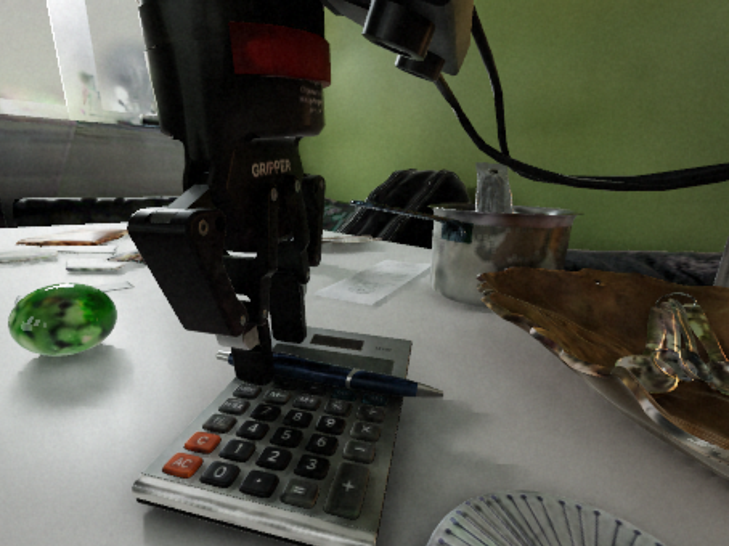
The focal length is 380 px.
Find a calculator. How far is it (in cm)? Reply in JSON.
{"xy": [293, 458], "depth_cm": 16.8}
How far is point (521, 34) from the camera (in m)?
1.145
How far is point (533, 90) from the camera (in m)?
1.140
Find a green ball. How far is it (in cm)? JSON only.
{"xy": [68, 305], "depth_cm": 26.9}
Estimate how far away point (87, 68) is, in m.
1.581
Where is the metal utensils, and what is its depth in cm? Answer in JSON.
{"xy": [660, 378], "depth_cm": 23.8}
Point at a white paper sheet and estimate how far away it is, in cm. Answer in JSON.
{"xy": [373, 278], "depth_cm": 53.1}
